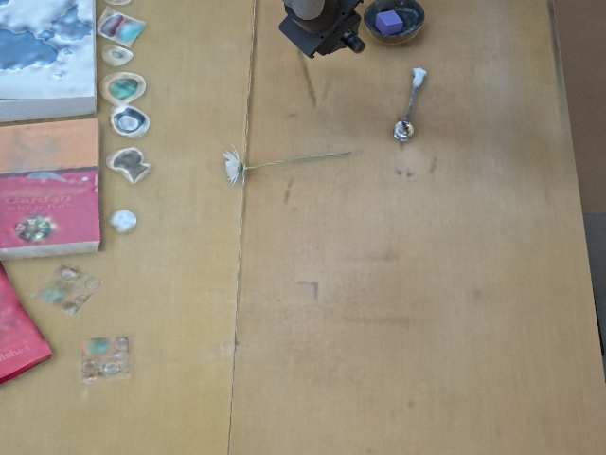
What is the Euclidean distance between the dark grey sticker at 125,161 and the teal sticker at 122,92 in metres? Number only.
0.13

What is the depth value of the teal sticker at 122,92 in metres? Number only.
2.11

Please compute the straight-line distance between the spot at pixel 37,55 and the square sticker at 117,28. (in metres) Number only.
0.14

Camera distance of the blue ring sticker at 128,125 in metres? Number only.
2.07

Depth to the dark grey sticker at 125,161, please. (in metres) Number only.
2.03

